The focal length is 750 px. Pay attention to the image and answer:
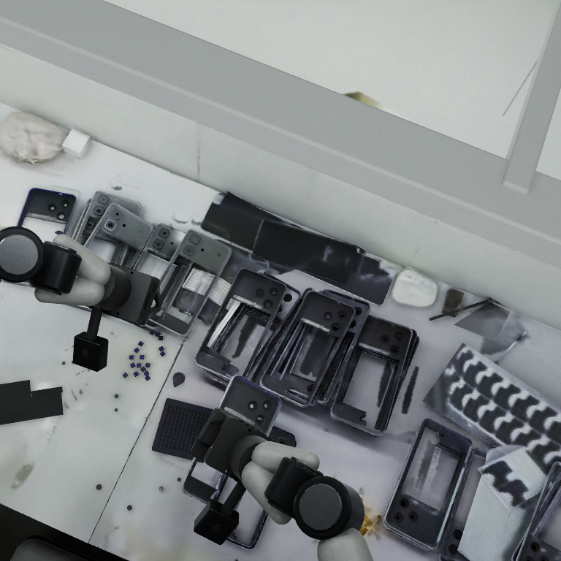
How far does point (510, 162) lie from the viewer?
1.716ft

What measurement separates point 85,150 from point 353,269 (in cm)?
51.4

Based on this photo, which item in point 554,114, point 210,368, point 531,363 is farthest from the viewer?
point 531,363

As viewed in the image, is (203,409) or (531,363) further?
(531,363)

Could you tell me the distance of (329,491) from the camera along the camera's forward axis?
2.543ft

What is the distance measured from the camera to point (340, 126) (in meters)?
0.526

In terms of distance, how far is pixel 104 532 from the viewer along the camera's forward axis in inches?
42.51

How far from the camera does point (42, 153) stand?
1286mm

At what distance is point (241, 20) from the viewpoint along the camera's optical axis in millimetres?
923

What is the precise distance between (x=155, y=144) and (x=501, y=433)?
0.731m

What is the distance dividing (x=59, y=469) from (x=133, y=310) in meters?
0.299

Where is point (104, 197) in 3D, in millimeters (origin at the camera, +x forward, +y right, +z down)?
(1256, -294, -139)

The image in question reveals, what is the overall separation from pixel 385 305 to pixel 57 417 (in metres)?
0.555

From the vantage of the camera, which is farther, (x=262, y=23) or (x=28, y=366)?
(x=28, y=366)

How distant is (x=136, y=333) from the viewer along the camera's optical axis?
3.939 ft

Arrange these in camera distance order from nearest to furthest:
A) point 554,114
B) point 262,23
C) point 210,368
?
point 554,114
point 262,23
point 210,368

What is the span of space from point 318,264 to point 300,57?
1.379ft

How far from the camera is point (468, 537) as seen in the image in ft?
3.642

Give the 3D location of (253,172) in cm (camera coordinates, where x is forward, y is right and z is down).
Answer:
(121.7, -4.4, -17.6)

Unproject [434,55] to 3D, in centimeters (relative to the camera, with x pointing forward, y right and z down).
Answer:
(85.3, 17.5, -25.5)

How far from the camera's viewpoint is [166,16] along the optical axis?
38.22 inches

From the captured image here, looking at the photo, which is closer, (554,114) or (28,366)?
(554,114)

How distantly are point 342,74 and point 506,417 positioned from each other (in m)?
0.594
